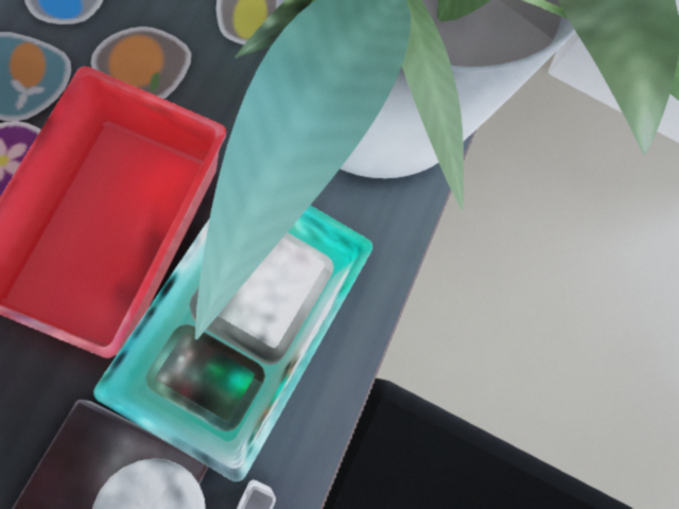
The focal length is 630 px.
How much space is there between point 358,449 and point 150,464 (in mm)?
356

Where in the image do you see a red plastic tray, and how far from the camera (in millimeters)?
(101, 140), 411 millimeters

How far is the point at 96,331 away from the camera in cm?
38.0

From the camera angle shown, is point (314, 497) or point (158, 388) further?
point (314, 497)

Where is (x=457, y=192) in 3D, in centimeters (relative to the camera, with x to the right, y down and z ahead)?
(5.3, -2.8, 28.1)

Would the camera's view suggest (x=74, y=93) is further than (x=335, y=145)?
Yes

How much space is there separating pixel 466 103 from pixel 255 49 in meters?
0.114

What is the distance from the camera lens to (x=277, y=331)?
0.356 metres

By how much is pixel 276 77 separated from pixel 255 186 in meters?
0.035

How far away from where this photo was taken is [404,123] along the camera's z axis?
0.338m

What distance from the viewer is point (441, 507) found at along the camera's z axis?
2.047 ft

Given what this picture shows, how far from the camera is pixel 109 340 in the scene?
379 millimetres

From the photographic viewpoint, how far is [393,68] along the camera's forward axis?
0.220 m

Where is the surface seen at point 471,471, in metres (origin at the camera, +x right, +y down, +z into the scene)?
(0.134, 0.219, 0.639)

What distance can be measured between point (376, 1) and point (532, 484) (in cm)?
56.2

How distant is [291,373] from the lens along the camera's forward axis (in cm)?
34.7

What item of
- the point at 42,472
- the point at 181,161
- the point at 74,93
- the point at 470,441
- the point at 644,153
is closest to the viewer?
the point at 644,153

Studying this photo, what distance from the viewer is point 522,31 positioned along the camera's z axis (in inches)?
12.95
